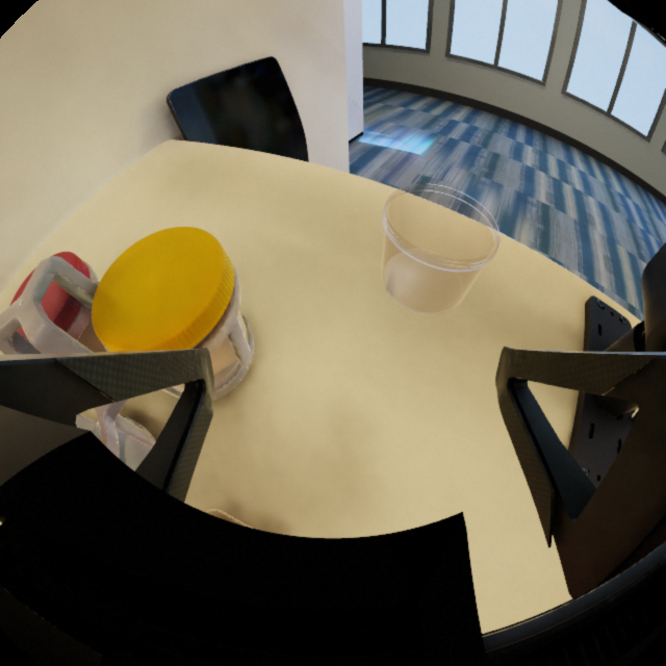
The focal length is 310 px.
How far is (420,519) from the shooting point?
6.60 inches

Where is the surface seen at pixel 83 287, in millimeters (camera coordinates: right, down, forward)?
(-154, -28, 144)

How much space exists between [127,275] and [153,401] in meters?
0.10

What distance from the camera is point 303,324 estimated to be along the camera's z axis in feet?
0.79

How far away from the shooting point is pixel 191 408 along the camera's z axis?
0.264 feet

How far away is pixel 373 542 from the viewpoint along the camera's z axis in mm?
14

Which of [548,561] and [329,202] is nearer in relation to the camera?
[548,561]

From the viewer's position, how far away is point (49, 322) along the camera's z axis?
100 millimetres

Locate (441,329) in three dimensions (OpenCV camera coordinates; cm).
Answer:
(8.8, -0.3, 23.7)

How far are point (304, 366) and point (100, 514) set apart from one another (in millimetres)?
208

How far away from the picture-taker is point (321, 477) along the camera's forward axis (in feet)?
0.60

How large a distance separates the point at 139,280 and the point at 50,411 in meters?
0.14

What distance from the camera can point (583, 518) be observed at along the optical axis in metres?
0.05

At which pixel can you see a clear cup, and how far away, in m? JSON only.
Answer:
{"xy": [434, 282], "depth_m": 0.202}

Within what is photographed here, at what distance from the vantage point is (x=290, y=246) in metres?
0.28

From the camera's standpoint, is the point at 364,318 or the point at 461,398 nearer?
the point at 461,398

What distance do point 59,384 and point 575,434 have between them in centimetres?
28.8

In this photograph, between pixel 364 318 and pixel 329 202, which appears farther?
pixel 329 202
